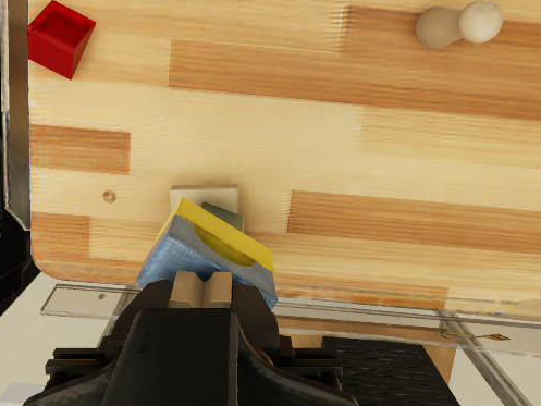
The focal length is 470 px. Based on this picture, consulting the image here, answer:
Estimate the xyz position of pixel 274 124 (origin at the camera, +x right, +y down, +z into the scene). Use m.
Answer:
(0.003, -0.050, 0.296)

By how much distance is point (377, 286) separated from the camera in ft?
1.103

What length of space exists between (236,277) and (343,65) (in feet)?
0.497

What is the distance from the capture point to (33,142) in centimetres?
28.9

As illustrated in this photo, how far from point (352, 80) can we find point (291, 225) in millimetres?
103

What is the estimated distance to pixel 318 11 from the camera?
27.6 centimetres

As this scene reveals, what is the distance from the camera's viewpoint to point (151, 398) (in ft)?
0.332

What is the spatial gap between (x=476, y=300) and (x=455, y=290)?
17mm

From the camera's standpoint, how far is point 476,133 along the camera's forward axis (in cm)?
30.6

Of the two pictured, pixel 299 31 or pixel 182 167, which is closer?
pixel 299 31

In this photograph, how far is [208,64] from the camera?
281mm

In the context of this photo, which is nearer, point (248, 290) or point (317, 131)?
point (248, 290)

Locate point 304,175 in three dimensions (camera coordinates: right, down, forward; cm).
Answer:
(2.2, -1.8, 30.8)

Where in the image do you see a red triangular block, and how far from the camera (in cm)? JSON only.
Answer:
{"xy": [58, 35], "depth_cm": 25.4}

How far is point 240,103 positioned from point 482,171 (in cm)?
16.5

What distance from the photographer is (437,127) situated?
11.94 inches

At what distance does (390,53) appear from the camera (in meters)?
0.287

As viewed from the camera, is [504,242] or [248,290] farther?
[504,242]
